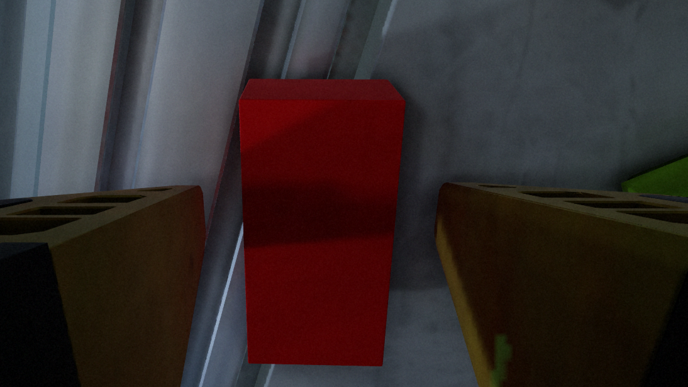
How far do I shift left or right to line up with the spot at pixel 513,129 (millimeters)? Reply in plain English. Measured sideways from the fingers, the position of the spot at pixel 513,129 is 48 mm to the right.
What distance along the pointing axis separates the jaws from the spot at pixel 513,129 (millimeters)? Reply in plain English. The remaining forward travel before the fingers are even with the spot at pixel 513,129 is 20 mm.
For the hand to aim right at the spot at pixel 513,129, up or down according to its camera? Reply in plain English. Per the wrist feed, pointing the jaws at the spot at pixel 513,129 needs a move up.
